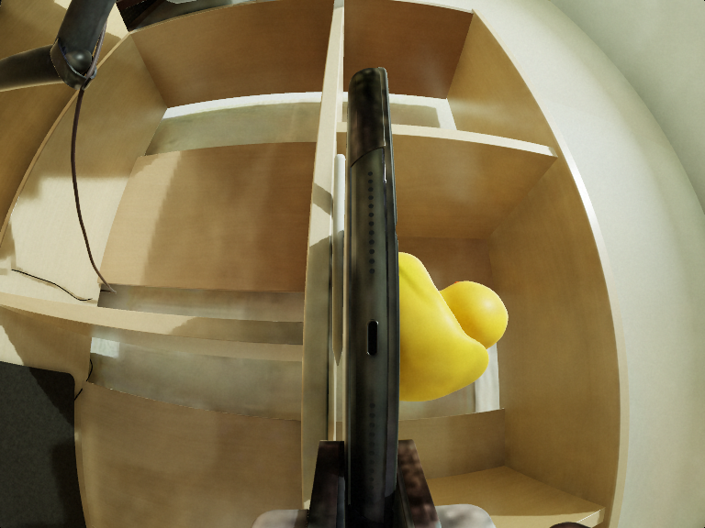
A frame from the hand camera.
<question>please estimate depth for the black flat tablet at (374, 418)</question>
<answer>5.9 centimeters.</answer>
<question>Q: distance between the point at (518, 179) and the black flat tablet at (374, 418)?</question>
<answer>36.7 centimeters.</answer>
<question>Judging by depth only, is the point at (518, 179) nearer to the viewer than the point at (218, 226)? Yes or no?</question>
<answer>Yes.</answer>
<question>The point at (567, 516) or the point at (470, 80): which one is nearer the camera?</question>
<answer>The point at (567, 516).</answer>
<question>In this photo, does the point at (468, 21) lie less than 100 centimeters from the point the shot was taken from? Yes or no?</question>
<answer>Yes.</answer>
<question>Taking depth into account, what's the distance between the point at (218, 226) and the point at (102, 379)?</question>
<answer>40.1 centimeters.</answer>
